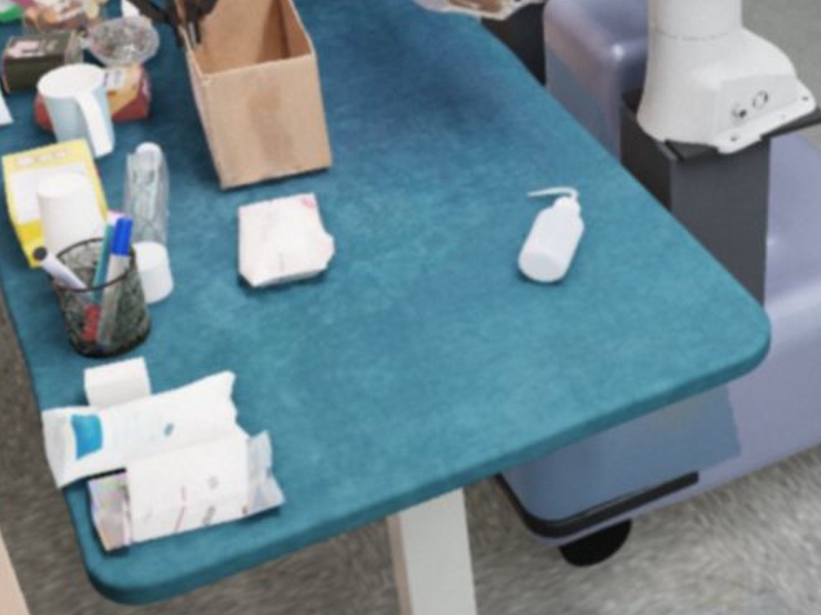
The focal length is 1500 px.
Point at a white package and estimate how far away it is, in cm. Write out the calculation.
Pixel: (170, 486)
Edge pixels: (92, 513), (270, 468)
Size in the image = sqrt((270 - 92)^2 + (513 - 468)^2) = 184 px
Actual size: about 16.1 cm
Depth = focal length * actual size / size in the image = 1500 * 16.1 / 184 = 131.3 cm
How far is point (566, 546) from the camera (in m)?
2.20
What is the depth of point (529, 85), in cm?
197.5
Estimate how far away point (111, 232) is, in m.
1.55
